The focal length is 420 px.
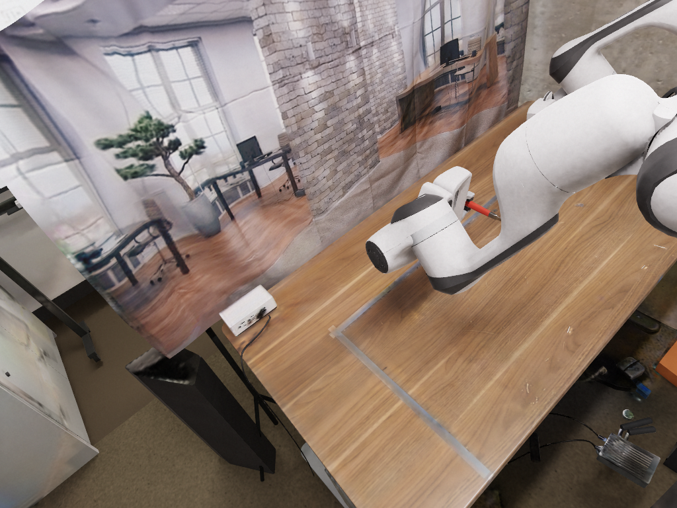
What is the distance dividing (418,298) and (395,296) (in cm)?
6.2

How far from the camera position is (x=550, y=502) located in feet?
4.716

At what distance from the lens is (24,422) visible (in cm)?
164.0

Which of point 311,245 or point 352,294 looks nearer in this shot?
point 352,294

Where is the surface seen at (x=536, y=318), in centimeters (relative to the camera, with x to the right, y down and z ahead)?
(46.1, 15.0, 97.1)

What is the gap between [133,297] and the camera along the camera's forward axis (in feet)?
3.277

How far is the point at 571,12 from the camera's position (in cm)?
139.5

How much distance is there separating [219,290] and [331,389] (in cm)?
44.6

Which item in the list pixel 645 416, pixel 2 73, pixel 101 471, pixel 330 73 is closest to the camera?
pixel 2 73

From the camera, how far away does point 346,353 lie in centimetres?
101.4

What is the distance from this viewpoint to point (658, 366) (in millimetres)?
1647

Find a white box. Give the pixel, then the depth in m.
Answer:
(244, 317), 1.111 m

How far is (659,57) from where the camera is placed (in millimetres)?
1275

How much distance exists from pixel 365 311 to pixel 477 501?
3.053 ft

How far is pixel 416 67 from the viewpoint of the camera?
125.0cm

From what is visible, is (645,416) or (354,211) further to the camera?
(645,416)

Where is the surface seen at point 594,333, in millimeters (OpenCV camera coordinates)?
(561, 173, 915)

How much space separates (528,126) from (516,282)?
25.01 inches
